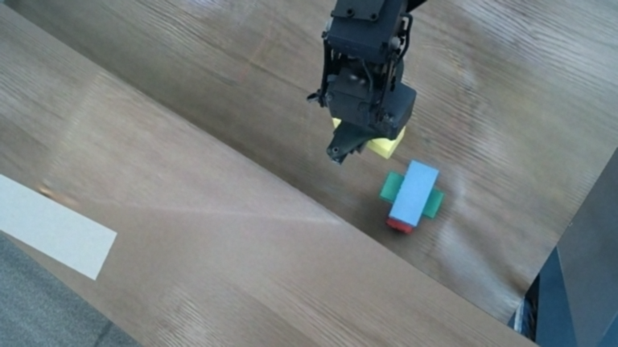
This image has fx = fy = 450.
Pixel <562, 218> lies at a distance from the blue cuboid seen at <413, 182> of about 18.9 centimetres.
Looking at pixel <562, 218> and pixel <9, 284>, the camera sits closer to pixel <562, 218>.
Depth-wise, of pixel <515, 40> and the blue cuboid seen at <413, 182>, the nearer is the blue cuboid seen at <413, 182>.
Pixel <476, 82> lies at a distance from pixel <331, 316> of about 32.5 centimetres.
